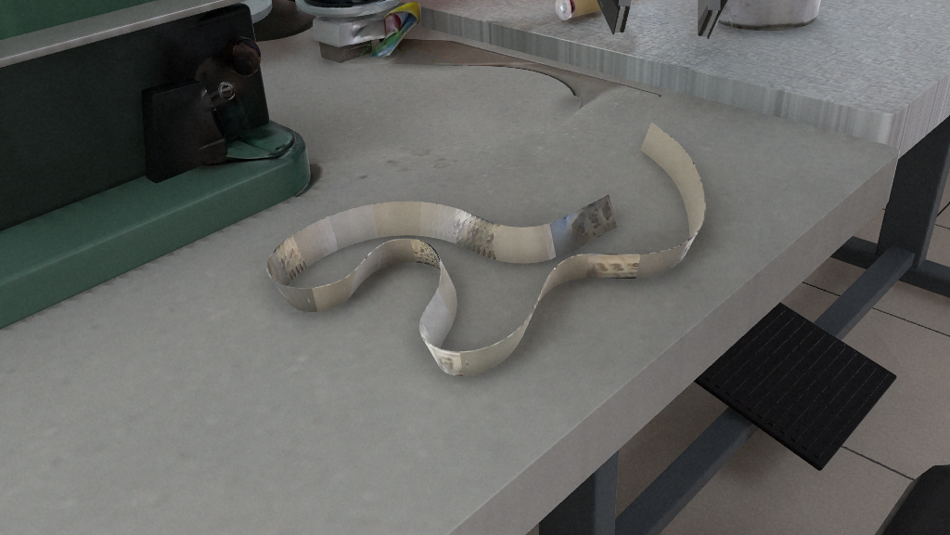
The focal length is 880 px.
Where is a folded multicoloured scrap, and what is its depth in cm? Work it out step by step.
Pixel: (394, 31)
Edge pixels: (372, 52), (417, 2)
Apparent size = √((417 - 372)² + (52 - 2)²) = 67 px
Actual size ≈ 5.2 cm
Depth = focal length · actual size / apparent size = 880 · 5.2 / 67 = 68.3 cm
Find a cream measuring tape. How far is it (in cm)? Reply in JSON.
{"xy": [528, 245], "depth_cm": 39.8}
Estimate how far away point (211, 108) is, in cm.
44.6
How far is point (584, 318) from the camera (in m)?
0.363
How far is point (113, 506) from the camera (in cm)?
28.6
